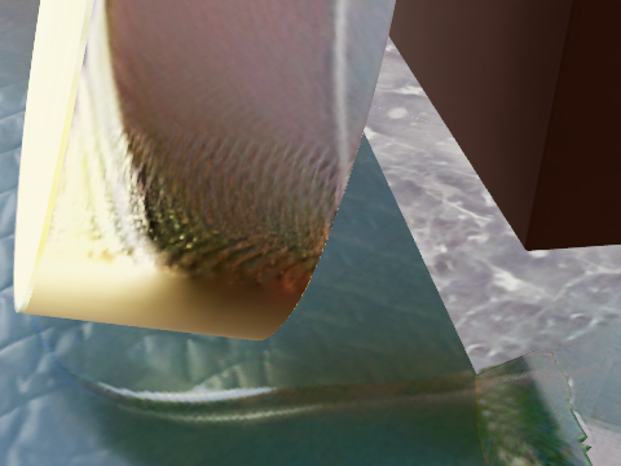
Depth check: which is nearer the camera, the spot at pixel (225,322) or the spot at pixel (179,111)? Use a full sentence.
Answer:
Between the spot at pixel (225,322) and the spot at pixel (179,111), the one closer to the camera is the spot at pixel (179,111).
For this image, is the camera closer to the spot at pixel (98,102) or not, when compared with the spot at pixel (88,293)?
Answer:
yes
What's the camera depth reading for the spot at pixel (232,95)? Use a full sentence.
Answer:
The estimated depth of the spot at pixel (232,95) from the camera is 431 mm.
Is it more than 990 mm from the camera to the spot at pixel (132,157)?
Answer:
no
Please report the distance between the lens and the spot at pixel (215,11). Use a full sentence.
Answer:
The spot at pixel (215,11) has a depth from the camera of 418 mm.
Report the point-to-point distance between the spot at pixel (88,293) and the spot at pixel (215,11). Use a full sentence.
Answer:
distance from the spot at pixel (88,293) to the spot at pixel (215,11) is roughly 149 mm
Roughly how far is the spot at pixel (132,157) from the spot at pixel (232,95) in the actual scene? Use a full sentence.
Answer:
The segment joining the spot at pixel (132,157) and the spot at pixel (232,95) has a length of 49 mm.
